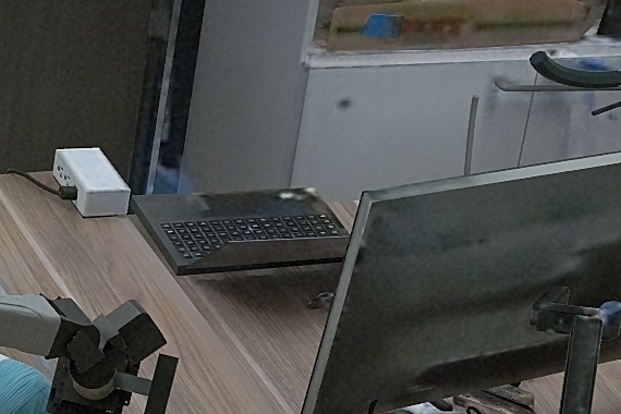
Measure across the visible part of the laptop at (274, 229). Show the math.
Physical size ≈ 31.3 cm
Endpoints: (150, 235), (344, 226)
Apparent size = √((344 − 150)² + (235 − 226)²) = 194 px
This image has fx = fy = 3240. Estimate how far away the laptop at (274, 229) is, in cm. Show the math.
Distance from the camera = focal length × physical size ÷ apparent size = 3240 × 31.3 ÷ 194 = 522.7 cm
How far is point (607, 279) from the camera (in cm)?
443.4
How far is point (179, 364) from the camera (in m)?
4.487
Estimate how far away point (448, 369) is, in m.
4.392
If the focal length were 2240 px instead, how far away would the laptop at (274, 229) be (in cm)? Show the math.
Distance from the camera = focal length × physical size ÷ apparent size = 2240 × 31.3 ÷ 194 = 361.4 cm
